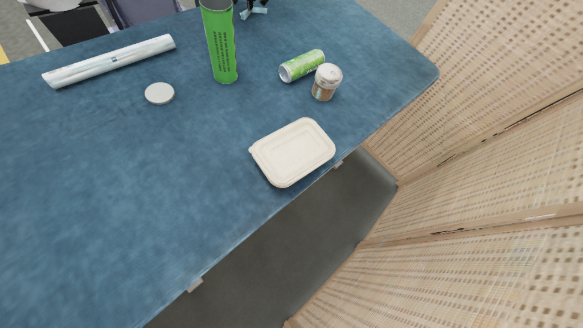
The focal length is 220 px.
Can you tell me which is farther away, the spot at (442, 275) or the jar @ (320, 94)?
jar @ (320, 94)
Can you tell me whether the spot at (471, 208) or the spot at (487, 163) is closer to the camera?
spot at (471, 208)
Give me the range from the camera to the long roll @ (122, 58). [cm] Just the number.
57.0
need distance the jar @ (320, 94) to the long roll @ (122, 58)
[cm] Just the number.
53.2
